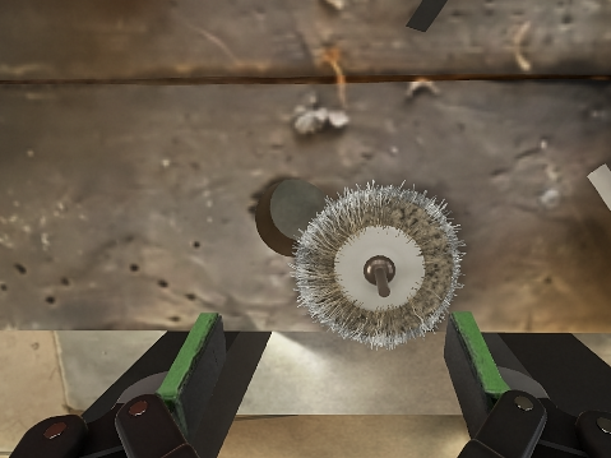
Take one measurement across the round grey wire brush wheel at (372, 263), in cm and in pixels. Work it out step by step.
Real span ≈ 9.8 cm
Opposite edges: (294, 254), (460, 275)
Span in pixels = √((460 - 294)² + (275 - 254)²) = 167 px
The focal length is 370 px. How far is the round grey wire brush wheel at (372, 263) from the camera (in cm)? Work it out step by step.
Depth = focal length × real span / span in pixels = 370 × 9.8 / 167 = 21.7 cm
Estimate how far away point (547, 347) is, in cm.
63.5
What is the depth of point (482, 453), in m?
0.08
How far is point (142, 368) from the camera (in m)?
0.57
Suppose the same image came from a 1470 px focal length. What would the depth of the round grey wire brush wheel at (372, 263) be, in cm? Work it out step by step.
Depth = focal length × real span / span in pixels = 1470 × 9.8 / 167 = 86.3 cm
